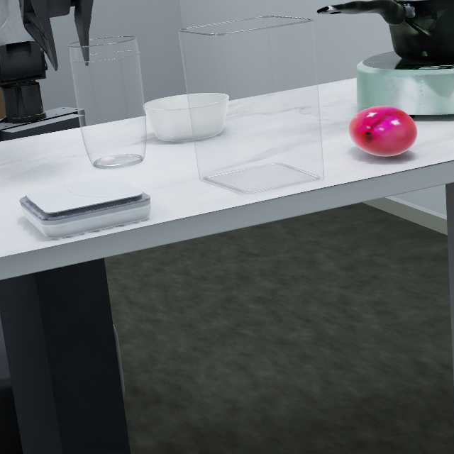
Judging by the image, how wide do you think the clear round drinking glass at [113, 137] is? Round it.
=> Approx. 8 centimetres
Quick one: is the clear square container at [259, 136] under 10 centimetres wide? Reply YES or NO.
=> NO
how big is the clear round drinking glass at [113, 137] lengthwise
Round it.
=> Approx. 17 centimetres
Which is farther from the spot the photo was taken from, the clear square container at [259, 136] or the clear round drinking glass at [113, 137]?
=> The clear round drinking glass
